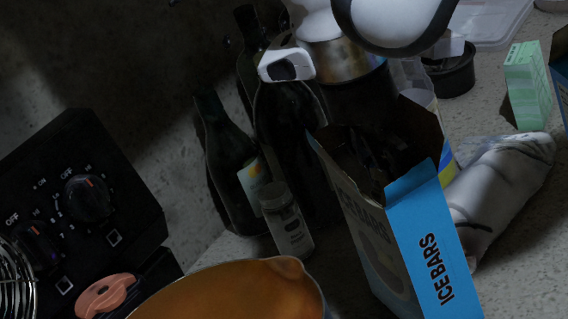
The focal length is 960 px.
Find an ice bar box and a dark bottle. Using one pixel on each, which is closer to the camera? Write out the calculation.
Ice bar box: at (438, 285), depth ≈ 100.8 cm
Dark bottle: at (229, 172), depth ≈ 126.2 cm
Comparison: 100.8 < 126.2
Closer to the camera: ice bar box
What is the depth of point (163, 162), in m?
1.247
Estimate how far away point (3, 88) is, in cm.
104.2
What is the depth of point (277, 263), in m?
0.953
